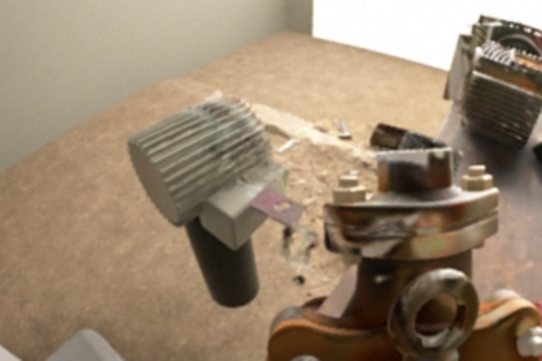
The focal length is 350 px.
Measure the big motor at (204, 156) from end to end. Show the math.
Actual size: about 35.3 cm
Endpoints: (181, 110), (246, 239)
Size in pixels = sqrt((246 - 181)^2 + (239 - 110)^2) = 144 px
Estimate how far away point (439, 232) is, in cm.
11.6
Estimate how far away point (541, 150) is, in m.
0.490
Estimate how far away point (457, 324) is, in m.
0.103
